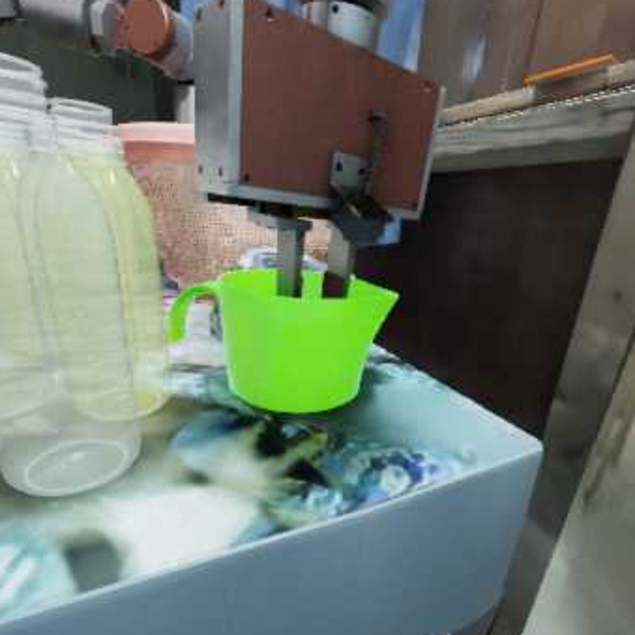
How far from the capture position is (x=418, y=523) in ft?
0.68

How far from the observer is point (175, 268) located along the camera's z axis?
621 mm

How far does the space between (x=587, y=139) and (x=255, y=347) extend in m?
0.35

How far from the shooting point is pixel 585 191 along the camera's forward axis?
493 millimetres

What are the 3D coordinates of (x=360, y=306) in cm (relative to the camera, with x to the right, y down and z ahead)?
(3.2, 0.0, 27.2)

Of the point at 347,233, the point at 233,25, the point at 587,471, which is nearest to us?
the point at 233,25

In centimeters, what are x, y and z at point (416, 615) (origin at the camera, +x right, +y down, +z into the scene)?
(6.9, 20.8, 23.4)

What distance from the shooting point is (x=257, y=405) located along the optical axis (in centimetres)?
28.3

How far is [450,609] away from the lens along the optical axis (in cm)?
24.8

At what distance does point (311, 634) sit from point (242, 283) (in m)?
0.26

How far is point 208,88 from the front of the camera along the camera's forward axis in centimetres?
22.5

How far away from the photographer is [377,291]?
317mm

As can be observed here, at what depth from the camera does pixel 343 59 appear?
238 mm

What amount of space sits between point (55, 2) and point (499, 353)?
0.79 m

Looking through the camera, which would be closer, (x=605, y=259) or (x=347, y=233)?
(x=347, y=233)

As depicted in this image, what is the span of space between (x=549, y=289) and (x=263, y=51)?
474mm
